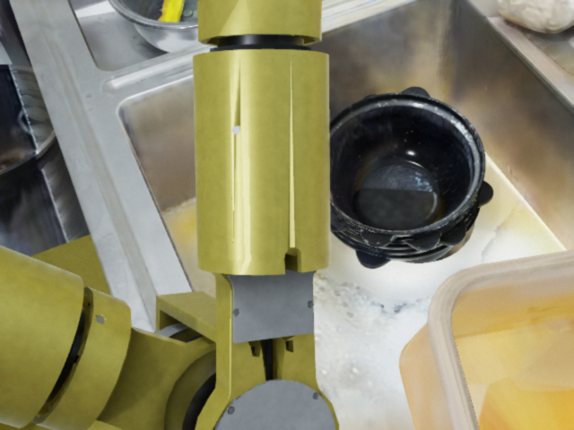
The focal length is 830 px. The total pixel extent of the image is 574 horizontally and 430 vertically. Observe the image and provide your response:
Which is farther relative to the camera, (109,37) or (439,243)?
(109,37)

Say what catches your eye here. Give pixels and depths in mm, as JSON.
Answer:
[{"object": "black bowl", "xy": [393, 158], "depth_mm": 1028}]

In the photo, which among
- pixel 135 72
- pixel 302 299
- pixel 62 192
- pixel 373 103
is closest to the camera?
pixel 302 299

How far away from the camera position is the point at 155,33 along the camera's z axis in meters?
1.257

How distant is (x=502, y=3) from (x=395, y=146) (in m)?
0.222

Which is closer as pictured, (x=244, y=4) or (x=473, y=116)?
(x=244, y=4)

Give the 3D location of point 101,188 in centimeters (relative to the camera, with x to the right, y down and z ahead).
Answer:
(-17.7, -2.5, 78.9)

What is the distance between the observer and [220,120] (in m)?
0.379

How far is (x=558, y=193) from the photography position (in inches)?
35.30

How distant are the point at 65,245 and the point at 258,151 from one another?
43.54 inches

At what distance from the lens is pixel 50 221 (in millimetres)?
1619

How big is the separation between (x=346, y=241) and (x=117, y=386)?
0.543 meters

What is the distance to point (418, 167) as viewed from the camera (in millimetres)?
1019

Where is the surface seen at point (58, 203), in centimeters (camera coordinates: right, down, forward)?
(-44.3, -2.2, 160.7)

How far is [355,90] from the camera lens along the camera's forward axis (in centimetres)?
100.7

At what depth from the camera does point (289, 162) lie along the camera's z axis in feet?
1.241

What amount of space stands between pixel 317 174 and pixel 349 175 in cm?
62.9

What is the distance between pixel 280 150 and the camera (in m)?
0.376
